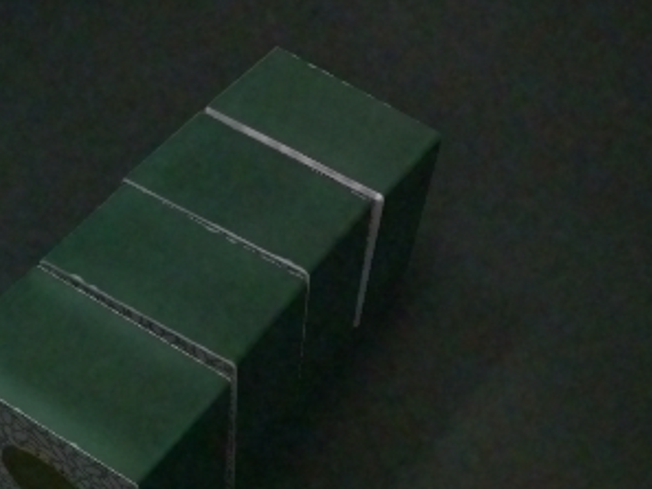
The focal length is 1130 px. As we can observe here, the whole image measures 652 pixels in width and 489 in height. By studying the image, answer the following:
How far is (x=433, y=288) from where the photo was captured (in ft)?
0.762

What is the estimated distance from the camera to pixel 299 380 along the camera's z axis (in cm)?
20.2

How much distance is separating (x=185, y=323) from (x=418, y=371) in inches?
2.41

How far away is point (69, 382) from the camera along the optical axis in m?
0.163

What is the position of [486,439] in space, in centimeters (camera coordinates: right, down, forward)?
(3.0, 3.6, 20.8)

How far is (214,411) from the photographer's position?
0.165m

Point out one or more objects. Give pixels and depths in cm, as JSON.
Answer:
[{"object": "dark green block", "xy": [315, 139], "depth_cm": 20.1}]

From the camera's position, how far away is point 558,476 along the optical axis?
0.669 ft

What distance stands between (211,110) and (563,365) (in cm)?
8.4

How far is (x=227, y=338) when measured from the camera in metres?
0.171

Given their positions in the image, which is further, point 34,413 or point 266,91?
point 266,91

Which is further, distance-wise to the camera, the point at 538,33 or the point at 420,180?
the point at 538,33

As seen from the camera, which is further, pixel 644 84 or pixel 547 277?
pixel 644 84

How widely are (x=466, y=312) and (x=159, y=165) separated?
0.235ft

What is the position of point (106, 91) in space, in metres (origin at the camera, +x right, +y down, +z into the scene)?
(-0.050, -0.035, 0.264)

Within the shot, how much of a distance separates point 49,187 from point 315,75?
2.62 inches

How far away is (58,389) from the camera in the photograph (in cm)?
16.2

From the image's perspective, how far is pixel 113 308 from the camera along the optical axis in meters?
0.176
